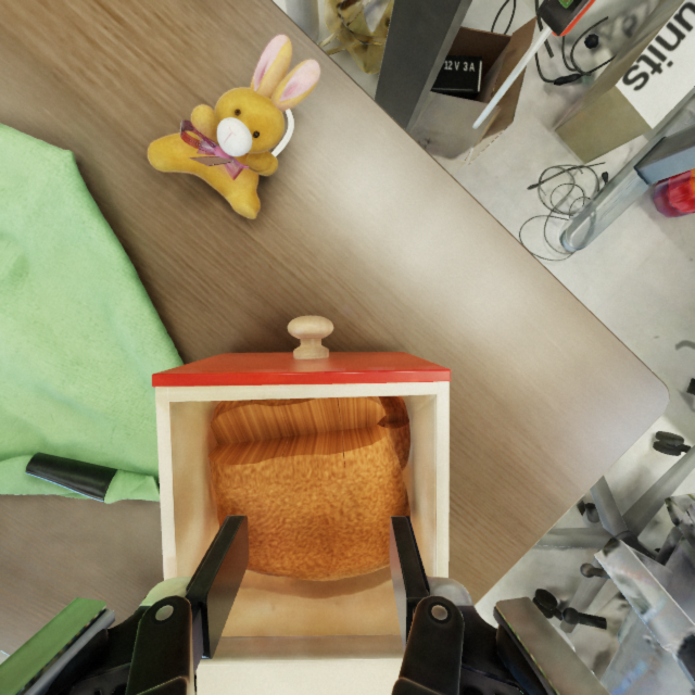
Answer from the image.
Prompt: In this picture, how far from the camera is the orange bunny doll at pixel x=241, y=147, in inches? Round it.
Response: I'd estimate 6 in.

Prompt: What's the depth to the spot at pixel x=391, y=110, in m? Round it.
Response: About 0.61 m.

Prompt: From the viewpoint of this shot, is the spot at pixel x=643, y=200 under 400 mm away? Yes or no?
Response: no

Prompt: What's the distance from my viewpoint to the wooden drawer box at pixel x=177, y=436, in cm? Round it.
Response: Roughly 13 cm from the viewpoint.

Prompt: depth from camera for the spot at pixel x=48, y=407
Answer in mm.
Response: 209 mm or so.

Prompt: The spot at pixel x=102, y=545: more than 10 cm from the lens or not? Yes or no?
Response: yes

